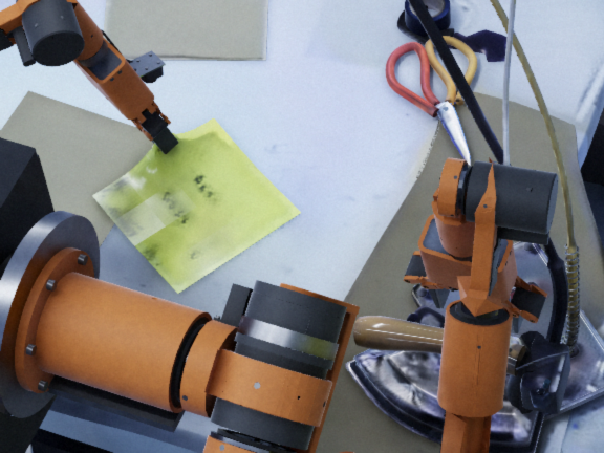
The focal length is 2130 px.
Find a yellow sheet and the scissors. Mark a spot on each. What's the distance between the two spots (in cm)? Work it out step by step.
Yellow sheet: pixel (217, 216), depth ≈ 244.0 cm
Scissors: pixel (455, 126), depth ≈ 249.6 cm
Difference in the image plane ≈ 29.3 cm
Depth difference = 249.6 − 244.0 = 5.6 cm
Distance = √(difference in the image plane² + depth difference²) = √(29.3² + 5.6²) = 29.8 cm
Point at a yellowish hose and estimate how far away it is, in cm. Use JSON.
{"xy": [572, 341], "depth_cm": 221.3}
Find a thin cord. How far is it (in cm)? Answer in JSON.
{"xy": [504, 87], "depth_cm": 186.6}
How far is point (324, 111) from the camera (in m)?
2.529
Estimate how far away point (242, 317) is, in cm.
163.3
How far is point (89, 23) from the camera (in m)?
2.240
